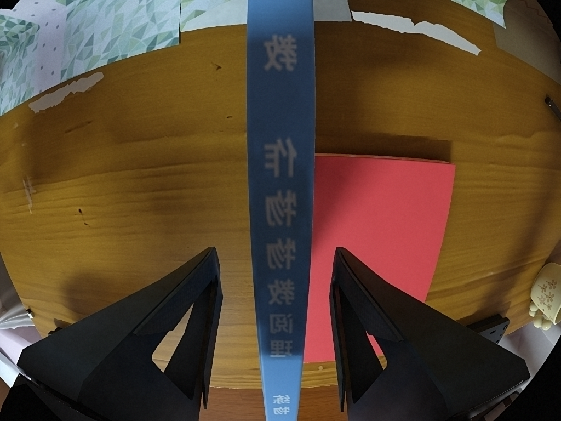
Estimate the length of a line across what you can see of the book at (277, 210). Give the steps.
Actual size ≈ 1.5 cm
Edge pixels: (249, 210), (313, 210)
Size in pixels = 313 − 249 = 64 px
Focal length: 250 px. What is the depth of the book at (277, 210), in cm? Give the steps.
Depth = focal length × actual size / size in pixels = 250 × 1.5 / 64 = 5.9 cm
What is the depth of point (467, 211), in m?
0.233
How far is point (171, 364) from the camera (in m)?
0.072
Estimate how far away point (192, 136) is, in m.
0.207
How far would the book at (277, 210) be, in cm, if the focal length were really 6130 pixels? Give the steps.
Depth = focal length × actual size / size in pixels = 6130 × 1.5 / 64 = 143.7 cm
